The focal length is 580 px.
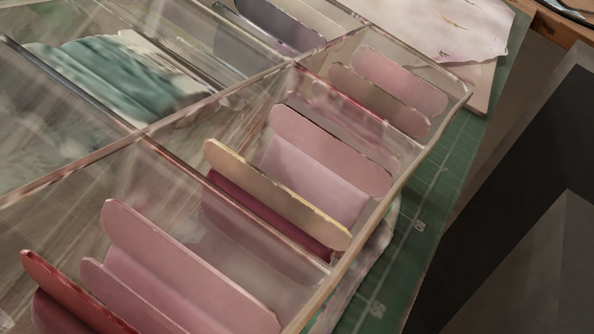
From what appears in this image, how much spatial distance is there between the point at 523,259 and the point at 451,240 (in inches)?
16.22

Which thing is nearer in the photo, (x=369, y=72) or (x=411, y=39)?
(x=369, y=72)

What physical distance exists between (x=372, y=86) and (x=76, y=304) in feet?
0.384

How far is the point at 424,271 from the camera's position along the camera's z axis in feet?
0.591

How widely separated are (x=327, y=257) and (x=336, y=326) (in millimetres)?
34

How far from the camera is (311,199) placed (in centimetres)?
15.5

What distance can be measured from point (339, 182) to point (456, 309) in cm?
63.7

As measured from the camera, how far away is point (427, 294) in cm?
73.9

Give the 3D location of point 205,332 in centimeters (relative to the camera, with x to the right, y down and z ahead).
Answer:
(-1.5, 2.8, 9.8)

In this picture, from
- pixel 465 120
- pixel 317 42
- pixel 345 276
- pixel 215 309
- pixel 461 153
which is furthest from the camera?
pixel 465 120

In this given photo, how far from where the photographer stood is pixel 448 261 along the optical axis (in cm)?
70.9

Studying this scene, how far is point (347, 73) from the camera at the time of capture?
179 millimetres

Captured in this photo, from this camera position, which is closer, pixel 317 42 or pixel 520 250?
pixel 317 42

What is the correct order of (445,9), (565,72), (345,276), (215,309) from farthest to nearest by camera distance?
(565,72)
(445,9)
(345,276)
(215,309)

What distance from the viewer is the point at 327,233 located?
0.381ft

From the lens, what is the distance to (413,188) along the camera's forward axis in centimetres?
21.9

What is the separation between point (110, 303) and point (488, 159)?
720mm

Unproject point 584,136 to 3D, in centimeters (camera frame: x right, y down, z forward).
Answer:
(29.7, -3.2, 59.0)

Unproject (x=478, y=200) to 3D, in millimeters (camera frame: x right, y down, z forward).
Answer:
(211, 39, 664)

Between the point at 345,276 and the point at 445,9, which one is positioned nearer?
the point at 345,276

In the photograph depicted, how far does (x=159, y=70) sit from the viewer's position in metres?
0.130

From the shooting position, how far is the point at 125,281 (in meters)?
0.102

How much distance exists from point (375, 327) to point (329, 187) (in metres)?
0.039
